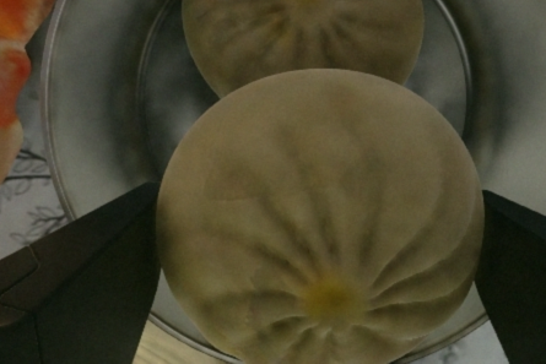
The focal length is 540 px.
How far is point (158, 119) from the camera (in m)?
0.154
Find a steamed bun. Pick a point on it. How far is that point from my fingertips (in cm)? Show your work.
Where the fingertips would meet: at (315, 210), depth ≈ 11.2 cm
Steamed bun: at (296, 266), depth ≈ 8.1 cm
Ahead = object depth − fingertip depth = 8.1 − 11.2 = -3.1 cm
Right of the fingertips ≈ -0.4 cm
Down from the fingertips ≈ 0.4 cm
Total distance = √(ahead² + right² + down²) = √((-3.1)² + (-0.4)² + 0.4²) = 3.2 cm
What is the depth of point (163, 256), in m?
0.094
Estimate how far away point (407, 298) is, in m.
0.086
